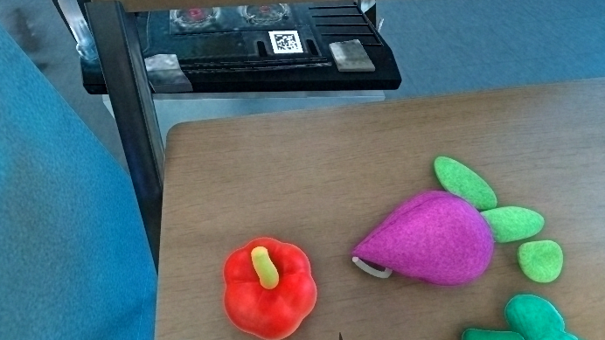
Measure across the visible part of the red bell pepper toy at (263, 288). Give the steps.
Physical size ~ 4.2 cm
Edge pixels: (225, 288), (316, 288)
Apparent size = 316 - 225 = 91 px
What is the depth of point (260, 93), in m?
0.52
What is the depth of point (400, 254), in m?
0.16
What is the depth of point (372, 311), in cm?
17.1
